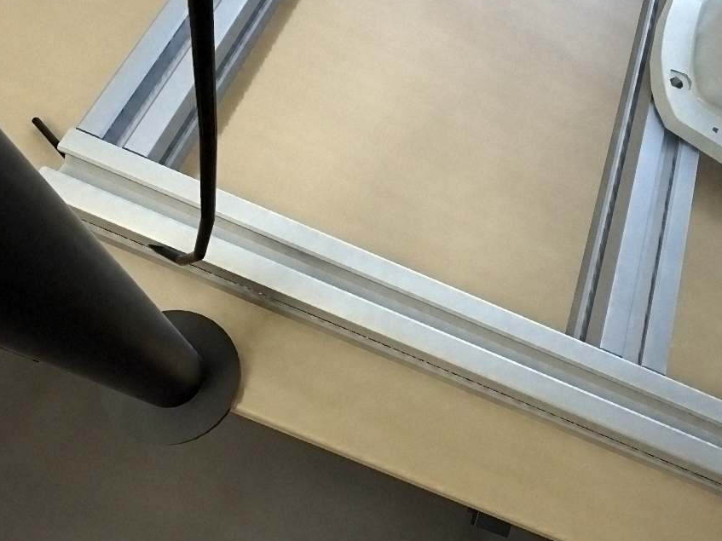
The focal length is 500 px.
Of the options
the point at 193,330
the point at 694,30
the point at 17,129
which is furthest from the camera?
the point at 694,30

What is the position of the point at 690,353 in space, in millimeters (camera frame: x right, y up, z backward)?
(200, -51, -300)

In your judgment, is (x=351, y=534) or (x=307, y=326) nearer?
(x=307, y=326)

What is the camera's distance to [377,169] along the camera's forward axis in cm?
31.0

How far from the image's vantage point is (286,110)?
314 mm

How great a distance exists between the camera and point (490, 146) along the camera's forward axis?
33.0cm

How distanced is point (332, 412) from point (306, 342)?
4.0 cm

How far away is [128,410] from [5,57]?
223 mm

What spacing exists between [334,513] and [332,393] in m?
0.75

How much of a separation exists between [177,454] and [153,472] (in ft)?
0.16

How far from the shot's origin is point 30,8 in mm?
310

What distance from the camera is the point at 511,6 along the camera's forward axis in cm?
37.8

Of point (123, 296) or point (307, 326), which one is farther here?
point (307, 326)

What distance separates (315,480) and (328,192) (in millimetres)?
764

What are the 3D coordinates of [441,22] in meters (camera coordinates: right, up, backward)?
(0.057, 0.175, -0.361)

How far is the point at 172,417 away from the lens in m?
0.23

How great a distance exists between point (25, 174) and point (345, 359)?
20.1cm

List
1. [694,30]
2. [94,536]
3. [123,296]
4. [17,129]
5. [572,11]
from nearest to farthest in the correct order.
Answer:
[123,296], [17,129], [694,30], [572,11], [94,536]

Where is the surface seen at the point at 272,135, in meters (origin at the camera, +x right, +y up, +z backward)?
(-0.054, 0.082, -0.307)

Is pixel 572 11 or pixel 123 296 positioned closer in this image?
pixel 123 296

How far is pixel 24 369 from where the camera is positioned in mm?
918

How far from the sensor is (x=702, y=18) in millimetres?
319

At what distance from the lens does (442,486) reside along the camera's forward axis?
0.821ft
